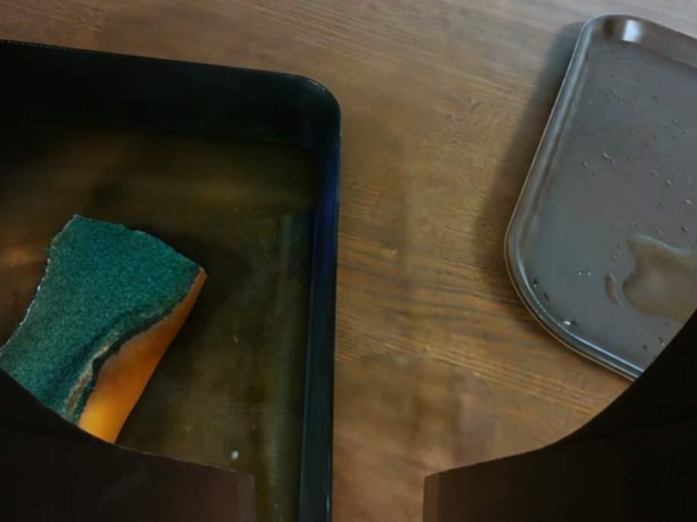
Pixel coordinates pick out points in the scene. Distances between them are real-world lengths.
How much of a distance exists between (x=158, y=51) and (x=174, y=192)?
0.386 feet

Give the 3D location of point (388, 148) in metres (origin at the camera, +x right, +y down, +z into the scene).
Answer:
(0.023, -0.066, 0.262)

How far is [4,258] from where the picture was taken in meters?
0.190

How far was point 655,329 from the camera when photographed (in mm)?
223

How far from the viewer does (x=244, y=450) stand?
16.7cm

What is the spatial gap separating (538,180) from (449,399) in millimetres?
130

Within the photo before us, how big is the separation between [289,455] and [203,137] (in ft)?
0.538

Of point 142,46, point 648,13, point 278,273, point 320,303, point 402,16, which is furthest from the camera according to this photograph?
point 648,13

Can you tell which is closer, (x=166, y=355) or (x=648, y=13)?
(x=166, y=355)

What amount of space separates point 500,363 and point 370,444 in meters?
0.071

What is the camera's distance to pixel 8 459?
0.031 m

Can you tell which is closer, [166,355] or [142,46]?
[166,355]

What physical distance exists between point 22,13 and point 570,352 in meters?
0.371

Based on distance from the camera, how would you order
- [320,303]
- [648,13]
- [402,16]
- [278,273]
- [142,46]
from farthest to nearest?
[648,13]
[402,16]
[142,46]
[278,273]
[320,303]

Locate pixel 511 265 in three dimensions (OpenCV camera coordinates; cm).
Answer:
(7.7, 0.2, 21.2)

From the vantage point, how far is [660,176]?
0.913ft

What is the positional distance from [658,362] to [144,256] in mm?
174

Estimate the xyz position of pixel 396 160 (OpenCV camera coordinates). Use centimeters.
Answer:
(2.8, -5.8, 25.8)

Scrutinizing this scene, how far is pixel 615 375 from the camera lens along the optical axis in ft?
0.692

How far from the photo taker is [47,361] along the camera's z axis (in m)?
0.150

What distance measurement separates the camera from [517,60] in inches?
12.70

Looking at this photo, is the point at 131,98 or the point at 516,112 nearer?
the point at 131,98

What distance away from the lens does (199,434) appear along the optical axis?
167mm
